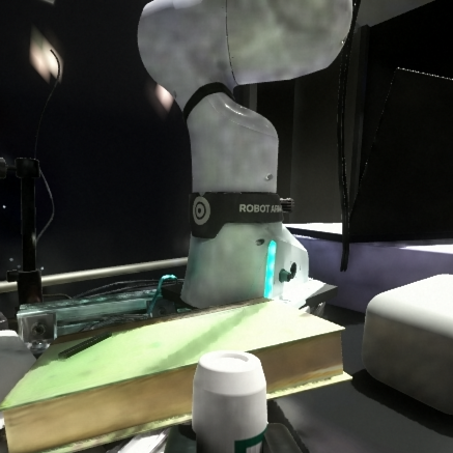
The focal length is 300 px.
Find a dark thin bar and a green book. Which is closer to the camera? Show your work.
Dark thin bar: pixel (107, 335), depth: about 26.1 cm
Green book: pixel (137, 398), depth: about 18.0 cm
Depths: 18.0 < 26.1
Answer: green book
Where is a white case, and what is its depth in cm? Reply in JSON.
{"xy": [444, 320], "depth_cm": 26.0}
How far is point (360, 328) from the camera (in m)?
0.46
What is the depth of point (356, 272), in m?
0.53
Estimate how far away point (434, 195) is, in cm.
53.3
